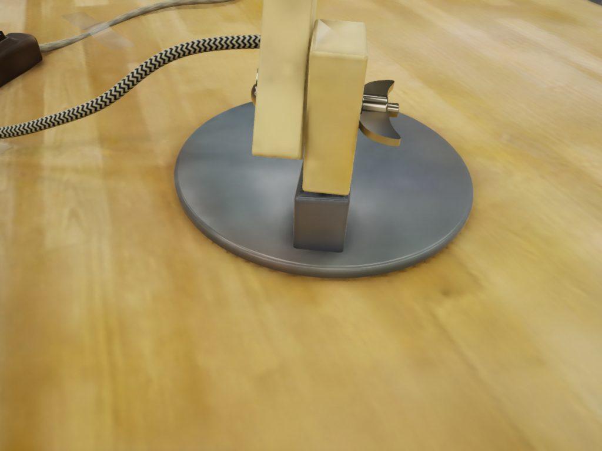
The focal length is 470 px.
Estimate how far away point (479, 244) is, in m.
0.21
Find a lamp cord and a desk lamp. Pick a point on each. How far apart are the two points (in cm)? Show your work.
Lamp cord: pixel (95, 107), depth ≈ 21.0 cm
Desk lamp: pixel (283, 162), depth ≈ 23.3 cm
Difference in the image plane ≈ 8.6 cm
Depth difference = 23.3 - 21.0 = 2.3 cm
Total distance = √(difference in the image plane² + depth difference²) = √(8.6² + 2.3²) = 8.9 cm
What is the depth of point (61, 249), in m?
0.19
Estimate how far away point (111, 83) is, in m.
0.30
